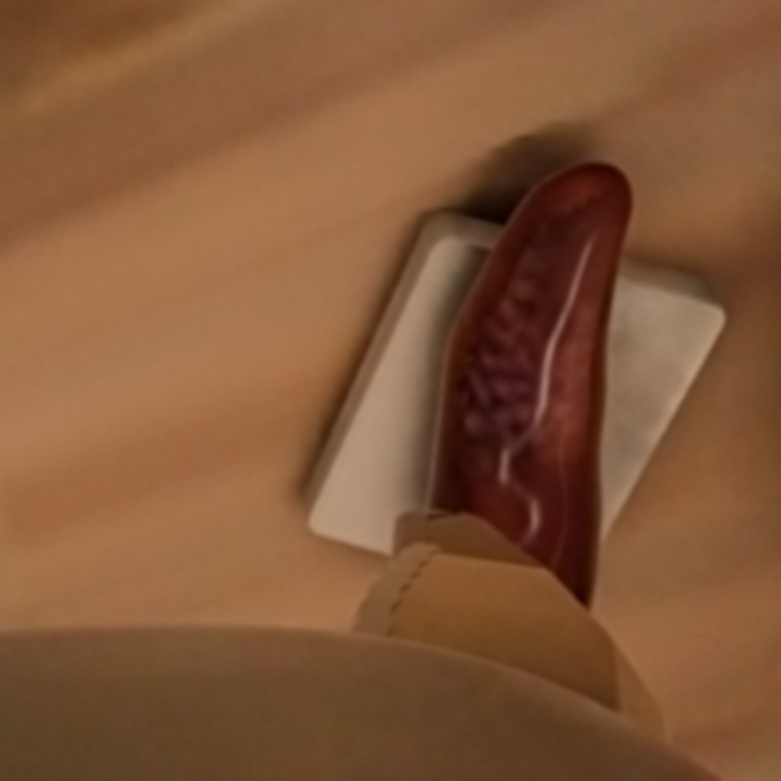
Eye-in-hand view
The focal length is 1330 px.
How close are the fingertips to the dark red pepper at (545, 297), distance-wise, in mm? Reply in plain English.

The distance separating the dark red pepper from the fingertips is 121 mm.

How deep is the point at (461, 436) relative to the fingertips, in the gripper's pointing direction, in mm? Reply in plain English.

Only counting the approach direction, the point at (461, 436) is forward of the fingertip plane by 104 mm.

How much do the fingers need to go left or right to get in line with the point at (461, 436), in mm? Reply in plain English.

The left/right gap between the gripper fingers and the point at (461, 436) measures 61 mm to the right.

